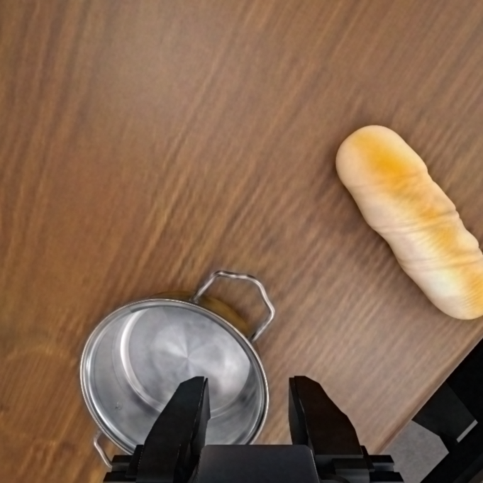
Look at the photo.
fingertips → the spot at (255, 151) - 12.1 centimeters.
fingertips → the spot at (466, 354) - 12.1 centimeters.
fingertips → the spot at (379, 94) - 15.7 centimeters.
